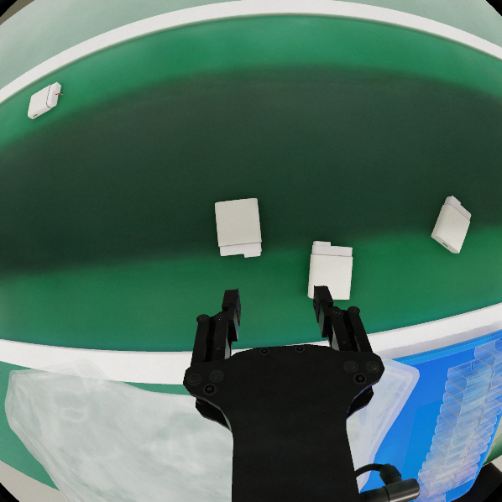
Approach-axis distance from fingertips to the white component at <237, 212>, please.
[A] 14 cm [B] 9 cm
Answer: [B]
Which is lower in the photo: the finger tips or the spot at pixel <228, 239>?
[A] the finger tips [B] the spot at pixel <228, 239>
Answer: [A]
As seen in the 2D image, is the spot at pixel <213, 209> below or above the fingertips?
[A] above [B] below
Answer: [A]
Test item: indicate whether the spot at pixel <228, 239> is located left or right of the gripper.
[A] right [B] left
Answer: [B]
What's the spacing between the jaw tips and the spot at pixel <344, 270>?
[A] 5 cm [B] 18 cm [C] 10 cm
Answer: [C]
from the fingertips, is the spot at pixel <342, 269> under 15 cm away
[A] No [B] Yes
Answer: [B]
